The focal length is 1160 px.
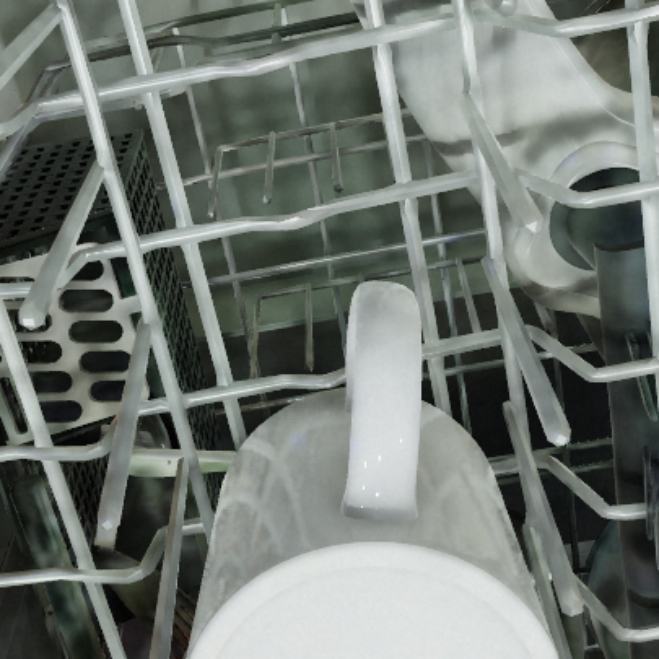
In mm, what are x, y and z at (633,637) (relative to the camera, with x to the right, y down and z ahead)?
(84, 85, 324)

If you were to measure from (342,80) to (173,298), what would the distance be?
174 millimetres

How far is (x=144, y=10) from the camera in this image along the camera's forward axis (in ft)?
2.218

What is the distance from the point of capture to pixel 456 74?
0.308 m

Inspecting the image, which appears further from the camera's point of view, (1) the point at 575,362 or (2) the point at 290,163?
(2) the point at 290,163

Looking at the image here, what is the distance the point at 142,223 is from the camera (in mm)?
591

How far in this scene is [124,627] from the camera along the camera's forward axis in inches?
26.97

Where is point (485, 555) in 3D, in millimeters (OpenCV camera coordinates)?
(33, 47, 245)

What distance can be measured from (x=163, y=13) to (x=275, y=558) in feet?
1.652

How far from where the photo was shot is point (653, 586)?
333mm

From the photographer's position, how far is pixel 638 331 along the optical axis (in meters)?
0.301

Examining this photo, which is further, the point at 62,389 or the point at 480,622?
the point at 62,389

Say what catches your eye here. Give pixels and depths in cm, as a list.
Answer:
- dishwasher rack (658,236): 27.5 cm

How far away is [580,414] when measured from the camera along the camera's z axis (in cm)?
86.1

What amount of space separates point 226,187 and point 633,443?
1.512 ft

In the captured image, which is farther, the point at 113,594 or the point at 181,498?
the point at 113,594

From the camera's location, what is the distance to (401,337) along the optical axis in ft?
0.814

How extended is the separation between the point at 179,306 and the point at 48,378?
94mm
